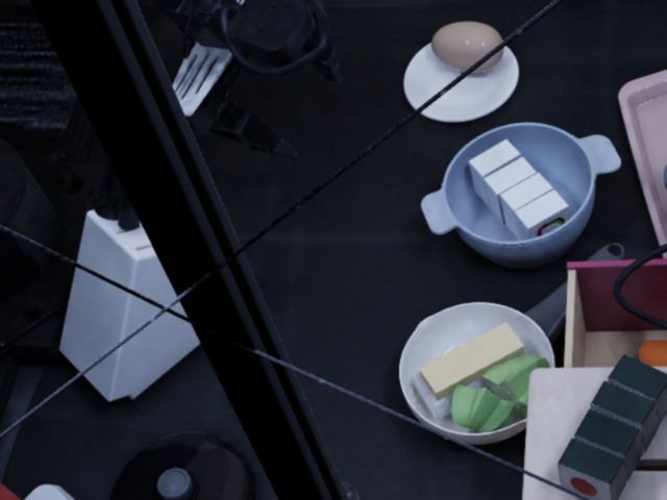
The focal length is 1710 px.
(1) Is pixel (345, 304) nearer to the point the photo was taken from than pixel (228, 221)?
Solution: no
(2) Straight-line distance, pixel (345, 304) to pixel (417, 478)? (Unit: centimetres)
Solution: approximately 17 cm
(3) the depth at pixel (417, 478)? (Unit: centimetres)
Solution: approximately 126 cm
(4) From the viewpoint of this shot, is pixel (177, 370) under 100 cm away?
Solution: no
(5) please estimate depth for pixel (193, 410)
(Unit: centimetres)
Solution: approximately 133 cm
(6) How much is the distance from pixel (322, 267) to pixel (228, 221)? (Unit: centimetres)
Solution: approximately 82 cm
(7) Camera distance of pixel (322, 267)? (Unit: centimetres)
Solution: approximately 139 cm
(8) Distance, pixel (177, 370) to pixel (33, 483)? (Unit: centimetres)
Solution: approximately 14 cm
